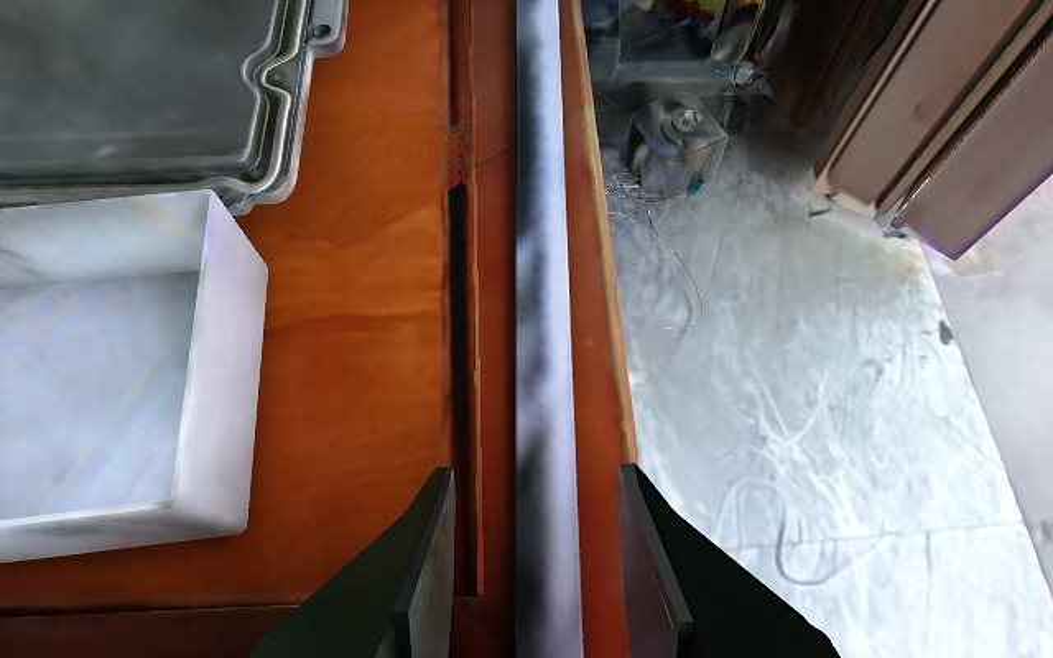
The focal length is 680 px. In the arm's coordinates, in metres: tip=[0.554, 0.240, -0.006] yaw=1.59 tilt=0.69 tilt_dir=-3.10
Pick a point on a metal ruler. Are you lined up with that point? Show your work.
Metal ruler: at (556, 504)
Where the gripper would land if it went straight down: (538, 525)
Error right in the image ≈ 0.006 m
Error up in the image ≈ 0.007 m
Image right, in the arm's axes = (cos(yaw), sin(yaw)) = (cos(1.59), sin(1.59)) = (-0.019, 1.000)
Image up, in the arm's axes = (-sin(yaw), cos(yaw)) = (-1.000, -0.019)
Move = error right * image right + error up * image up = 0.006 * (-0.019, 1.000) + 0.007 * (-1.000, -0.019) = (-0.007, 0.006) m
Goal = tip + move = (0.554, 0.240) + (-0.007, 0.006) = (0.547, 0.246) m
Distance to move = sqrt((-0.007)^2 + 0.006^2) = 0.009 m
Lined up (within 0.02 m)? 0.009 < 0.02, so yes
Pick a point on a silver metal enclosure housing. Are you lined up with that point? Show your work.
Silver metal enclosure housing: at (323, 32)
Where the gripper would land if it went straight down: (538, 525)
Error right in the image ≈ -0.090 m
Error up in the image ≈ 0.202 m
Image right, in the arm's axes = (cos(yaw), sin(yaw)) = (cos(1.59), sin(1.59)) = (-0.019, 1.000)
Image up, in the arm's axes = (-sin(yaw), cos(yaw)) = (-1.000, -0.019)
Move = error right * image right + error up * image up = -0.090 * (-0.019, 1.000) + 0.202 * (-1.000, -0.019) = (-0.200, -0.094) m
Goal = tip + move = (0.554, 0.240) + (-0.200, -0.094) = (0.354, 0.146) m
Distance to move = sqrt((-0.200)^2 + (-0.094)^2) = 0.221 m
Lined up (within 0.02 m)? 0.221 >= 0.02, so no
